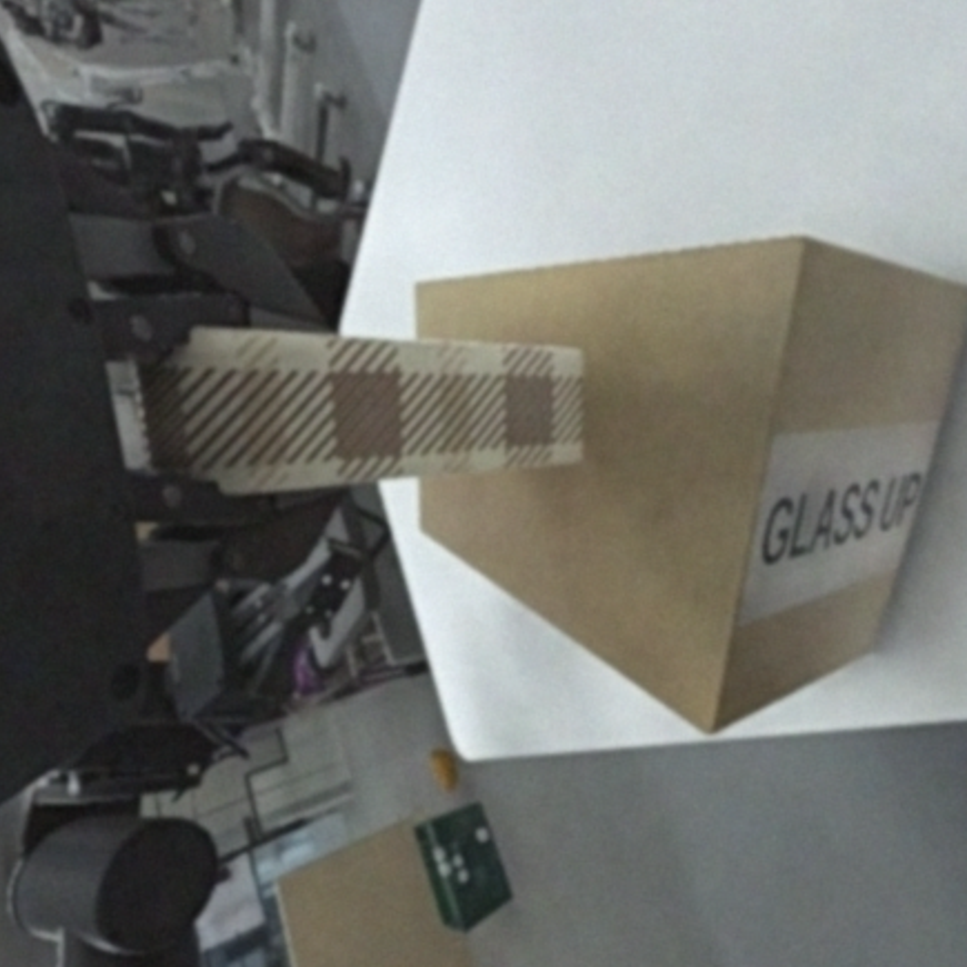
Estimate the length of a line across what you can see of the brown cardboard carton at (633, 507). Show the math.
Physical size ~ 13.9 cm
Edges: (592, 653), (709, 244)
Apparent size = sqrt((709 - 592)**2 + (653 - 244)**2) = 425 px
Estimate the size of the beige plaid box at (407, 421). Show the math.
Physical size ~ 10.1 cm
Edges: (135, 406), (584, 431)
Apparent size = sqrt((584 - 135)**2 + (431 - 406)**2) = 450 px
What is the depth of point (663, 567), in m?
0.18
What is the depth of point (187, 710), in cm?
33.6
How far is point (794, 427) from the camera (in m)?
0.15
